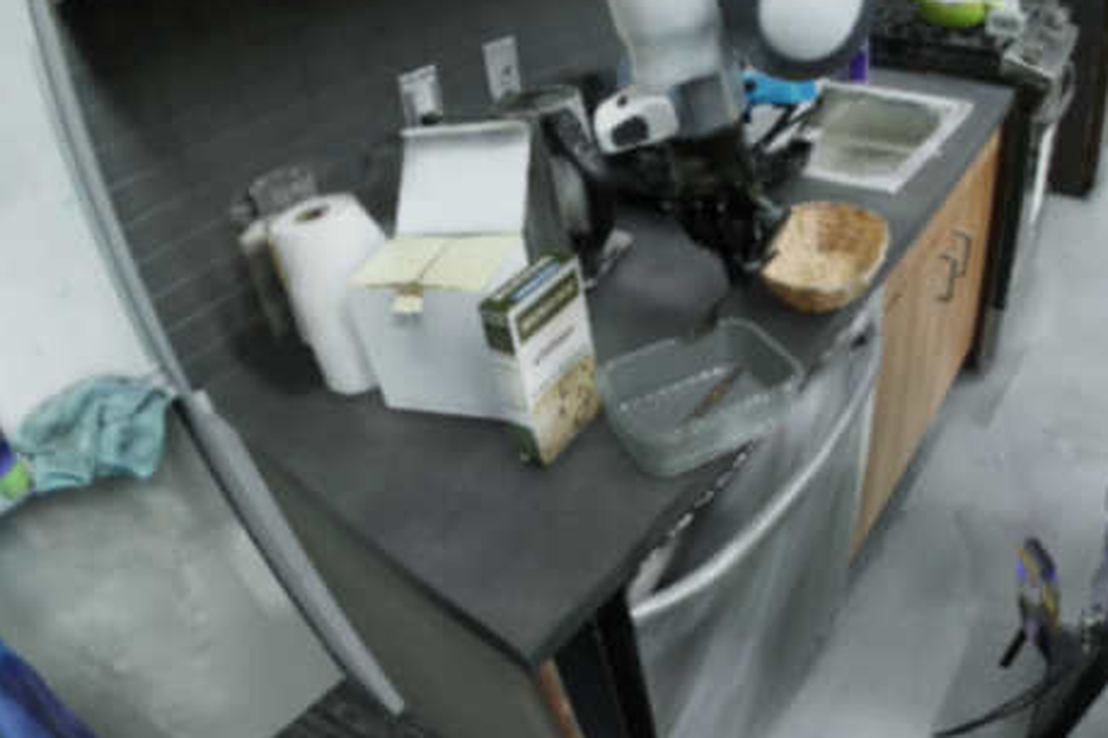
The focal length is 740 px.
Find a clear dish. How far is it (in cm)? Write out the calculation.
Pixel: (642, 419)
Edge pixels: (614, 429), (790, 354)
Span in pixels = sqrt((790 - 614)**2 + (429 - 354)**2) = 191 px
Actual span ~ 17.9 cm
Distance from the camera = focal length * actual span / span in pixels = 740 * 17.9 / 191 = 69.4 cm
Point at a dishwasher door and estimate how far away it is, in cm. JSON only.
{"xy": [775, 543], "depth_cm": 86.9}
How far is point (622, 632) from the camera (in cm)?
65.1
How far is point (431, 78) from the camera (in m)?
1.017
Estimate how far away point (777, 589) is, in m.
0.939
